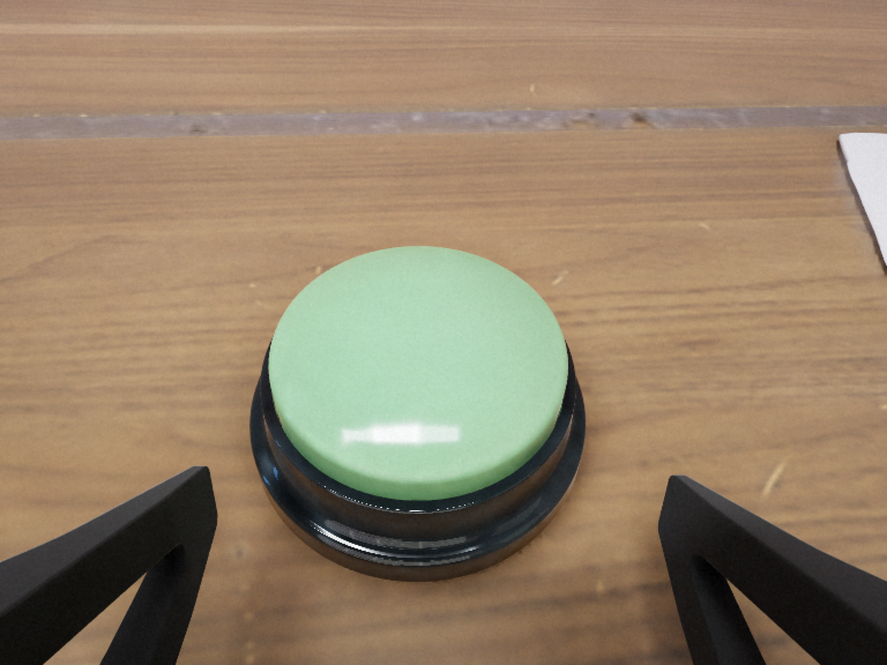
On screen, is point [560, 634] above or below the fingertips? below
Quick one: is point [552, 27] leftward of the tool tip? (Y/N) N
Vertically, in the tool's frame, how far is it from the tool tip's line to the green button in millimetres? 8 up
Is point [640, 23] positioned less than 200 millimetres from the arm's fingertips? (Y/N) N
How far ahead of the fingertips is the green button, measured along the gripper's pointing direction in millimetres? 7
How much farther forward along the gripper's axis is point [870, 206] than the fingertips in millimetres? 139
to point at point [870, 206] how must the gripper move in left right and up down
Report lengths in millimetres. 168 to the right, 23 up
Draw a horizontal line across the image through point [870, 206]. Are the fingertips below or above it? below
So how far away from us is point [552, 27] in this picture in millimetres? 341
